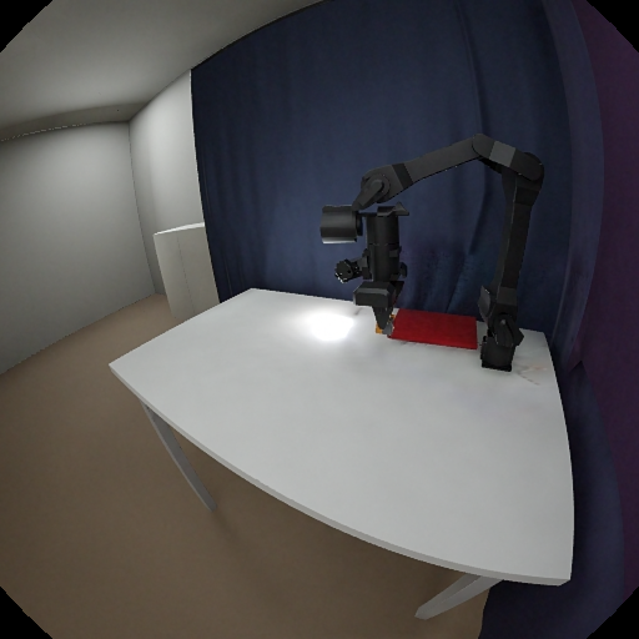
Which is the more faraway one, the surface at [179, 395] or the red notebook near [407, 321]?
[a] the surface at [179, 395]
[b] the red notebook near [407, 321]
b

Are the camera and the surface at [449, 521] separated by more than 50 cm?
[a] No
[b] Yes
a

What depth would a depth sensor at the camera report for the surface at [229, 262]?
[a] 114 cm
[b] 52 cm
[c] 250 cm
[d] 24 cm
a

Give the depth of the surface at [600, 371] relative to the camera.
[a] 28 cm
[b] 54 cm
a

